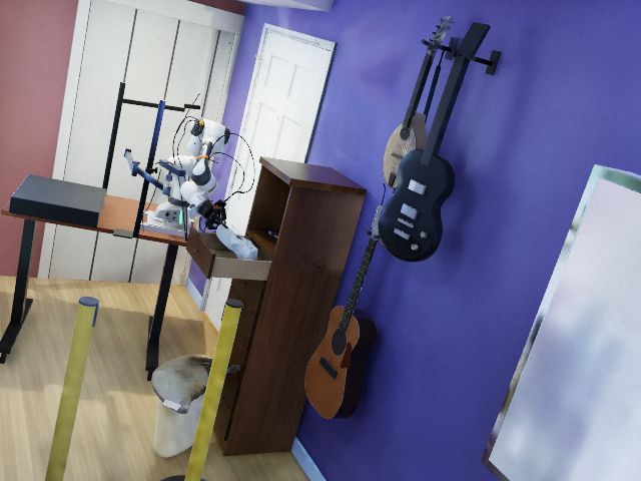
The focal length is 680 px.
> What depth does the camera see the acoustic guitar at 330,390 at (feet)?
10.1 feet
> How far into the scene is the barrier post at 79,347, counting from the camera (feet)?
8.1 feet
> Depth reading at the black guitar at 407,229 (feet)?
8.7 feet
> Is the separation between the mandolin at 410,125 and the camera under 5 feet? Yes or no?
No
> What's the depth of point 143,38 in this frame (feet)?
14.9 feet
